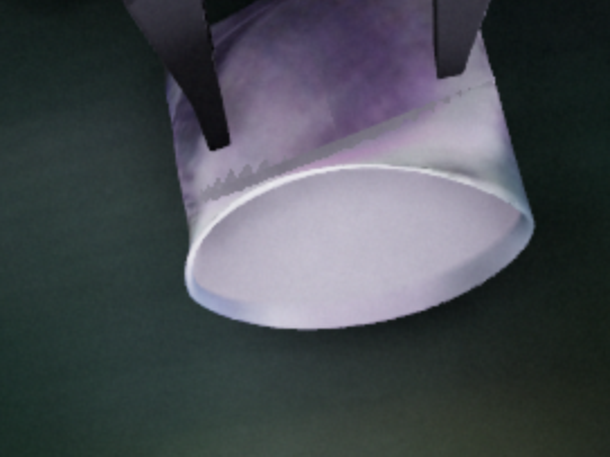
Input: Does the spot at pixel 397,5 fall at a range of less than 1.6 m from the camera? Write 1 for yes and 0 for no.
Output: 1
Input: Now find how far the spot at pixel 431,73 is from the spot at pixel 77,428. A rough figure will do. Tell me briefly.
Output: Straight line: 0.14 m.
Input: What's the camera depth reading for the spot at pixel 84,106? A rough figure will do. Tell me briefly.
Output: 1.07 m from the camera.
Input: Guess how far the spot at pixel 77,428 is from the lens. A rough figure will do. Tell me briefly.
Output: It's about 1.03 m away.
